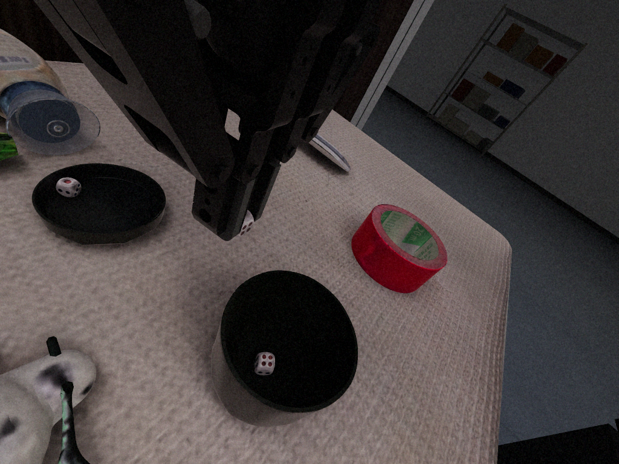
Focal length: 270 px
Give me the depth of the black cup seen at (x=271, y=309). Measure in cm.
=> around 18.7 centimetres
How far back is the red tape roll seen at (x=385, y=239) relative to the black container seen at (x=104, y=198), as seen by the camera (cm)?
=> around 5.5 centimetres
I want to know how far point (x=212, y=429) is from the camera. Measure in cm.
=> around 15.3 centimetres
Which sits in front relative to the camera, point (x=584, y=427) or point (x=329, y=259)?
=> point (x=329, y=259)
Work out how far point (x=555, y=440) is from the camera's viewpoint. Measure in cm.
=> around 32.2 centimetres
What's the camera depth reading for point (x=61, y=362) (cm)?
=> around 12.4 centimetres
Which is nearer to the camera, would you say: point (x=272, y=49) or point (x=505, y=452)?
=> point (x=272, y=49)
